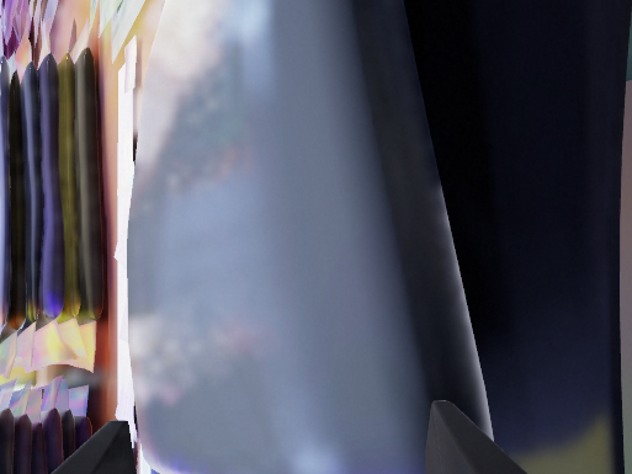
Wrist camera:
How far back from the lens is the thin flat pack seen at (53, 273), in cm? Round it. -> Looks like 57 cm.
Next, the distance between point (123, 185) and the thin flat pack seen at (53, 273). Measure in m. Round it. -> Straight line: 0.12 m.
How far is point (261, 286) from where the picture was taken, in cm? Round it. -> Approximately 16 cm.
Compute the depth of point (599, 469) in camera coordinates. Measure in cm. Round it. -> Approximately 15 cm.
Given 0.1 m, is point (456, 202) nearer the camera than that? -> no
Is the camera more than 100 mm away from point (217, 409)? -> yes
